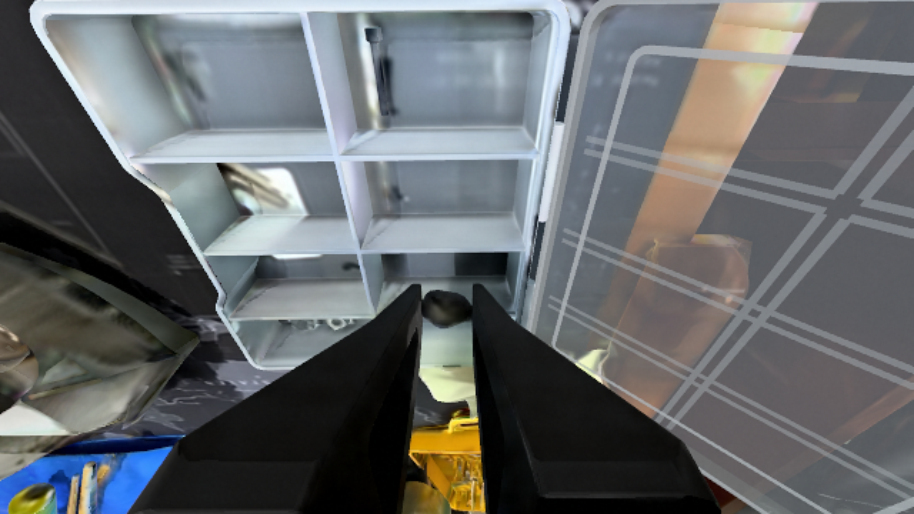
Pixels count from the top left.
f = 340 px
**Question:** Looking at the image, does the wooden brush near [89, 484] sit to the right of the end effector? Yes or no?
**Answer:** No.

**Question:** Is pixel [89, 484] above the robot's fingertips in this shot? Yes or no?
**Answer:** No.

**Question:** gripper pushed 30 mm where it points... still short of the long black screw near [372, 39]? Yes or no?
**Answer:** No.

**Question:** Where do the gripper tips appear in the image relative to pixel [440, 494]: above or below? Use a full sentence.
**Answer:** In the image, the gripper tips are above pixel [440, 494].

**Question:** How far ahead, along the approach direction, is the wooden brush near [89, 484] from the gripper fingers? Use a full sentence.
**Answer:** The approach depth from the fingertips to the wooden brush near [89, 484] is about 13 mm.

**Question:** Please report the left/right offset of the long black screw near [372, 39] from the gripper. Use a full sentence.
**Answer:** The lateral offset of the long black screw near [372, 39] from the gripper fingertips is 19 mm to the left.

